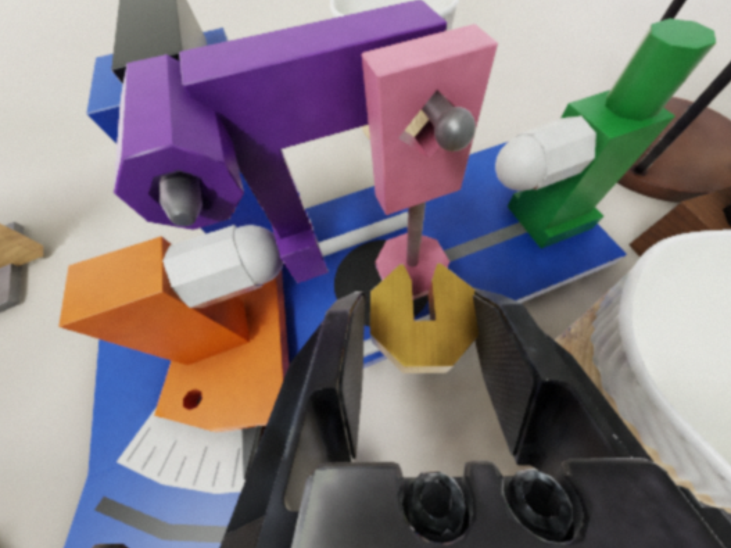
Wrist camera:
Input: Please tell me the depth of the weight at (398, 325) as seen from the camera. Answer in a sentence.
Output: The weight at (398, 325) appears at a camera distance of 9.4 cm.
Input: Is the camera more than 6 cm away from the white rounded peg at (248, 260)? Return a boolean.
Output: True
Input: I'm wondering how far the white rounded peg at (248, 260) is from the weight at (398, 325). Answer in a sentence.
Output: Measured point to point, the weight at (398, 325) and the white rounded peg at (248, 260) are 5.3 cm apart.
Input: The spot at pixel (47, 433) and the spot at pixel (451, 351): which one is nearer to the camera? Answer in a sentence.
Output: Of the two, the spot at pixel (47, 433) and the spot at pixel (451, 351), the one nearest the camera is the spot at pixel (451, 351).
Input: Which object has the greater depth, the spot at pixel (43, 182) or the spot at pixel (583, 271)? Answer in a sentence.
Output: Between the spot at pixel (43, 182) and the spot at pixel (583, 271), the one lying at greater depth is the spot at pixel (43, 182).
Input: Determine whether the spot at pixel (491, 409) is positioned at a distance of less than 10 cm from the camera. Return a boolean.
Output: False
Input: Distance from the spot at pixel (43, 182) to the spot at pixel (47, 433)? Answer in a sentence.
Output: In the real scene, the spot at pixel (47, 433) and the spot at pixel (43, 182) are separated by 20.3 cm, point to point.
